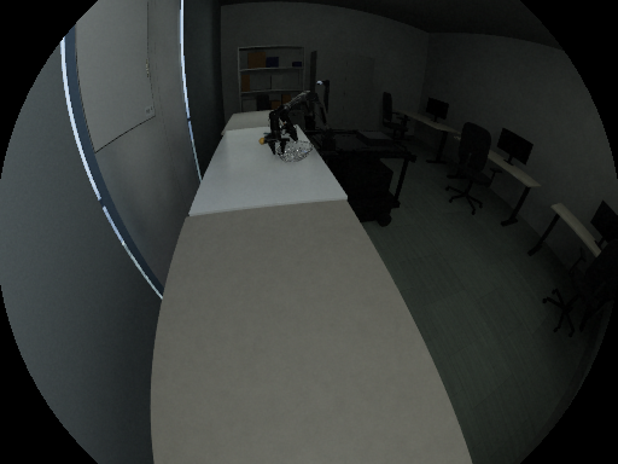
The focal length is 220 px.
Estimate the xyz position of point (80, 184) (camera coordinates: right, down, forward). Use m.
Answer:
(-0.913, -0.190, 0.495)

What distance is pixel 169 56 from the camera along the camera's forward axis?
1.112 m

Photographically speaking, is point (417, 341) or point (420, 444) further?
point (417, 341)

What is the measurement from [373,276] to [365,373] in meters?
0.317

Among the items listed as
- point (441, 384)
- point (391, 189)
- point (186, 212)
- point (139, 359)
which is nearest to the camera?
point (441, 384)

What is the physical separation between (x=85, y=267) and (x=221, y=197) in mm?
715

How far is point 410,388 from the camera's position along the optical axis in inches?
15.49

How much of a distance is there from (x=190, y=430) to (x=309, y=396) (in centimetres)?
30.4

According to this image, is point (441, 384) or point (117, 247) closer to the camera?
point (441, 384)

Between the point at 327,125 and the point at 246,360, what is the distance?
1313 millimetres

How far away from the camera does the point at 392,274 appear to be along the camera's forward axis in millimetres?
1585

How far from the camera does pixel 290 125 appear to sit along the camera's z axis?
1358mm

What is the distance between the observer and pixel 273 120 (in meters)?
1.135

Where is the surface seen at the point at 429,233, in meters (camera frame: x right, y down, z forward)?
(1.227, 0.019, 1.972)

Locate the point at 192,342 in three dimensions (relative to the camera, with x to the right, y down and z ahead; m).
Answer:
(-0.312, 0.296, 0.468)

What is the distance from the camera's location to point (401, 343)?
49.1 centimetres

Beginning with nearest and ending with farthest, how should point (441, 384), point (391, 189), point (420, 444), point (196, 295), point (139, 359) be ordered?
point (420, 444)
point (441, 384)
point (196, 295)
point (139, 359)
point (391, 189)

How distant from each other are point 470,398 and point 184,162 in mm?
2984

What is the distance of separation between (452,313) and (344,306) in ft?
4.166

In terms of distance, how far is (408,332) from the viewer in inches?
20.22

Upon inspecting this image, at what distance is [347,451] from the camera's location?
0.288 metres

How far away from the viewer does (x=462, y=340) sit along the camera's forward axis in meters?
1.121

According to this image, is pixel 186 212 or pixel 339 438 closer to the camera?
pixel 339 438
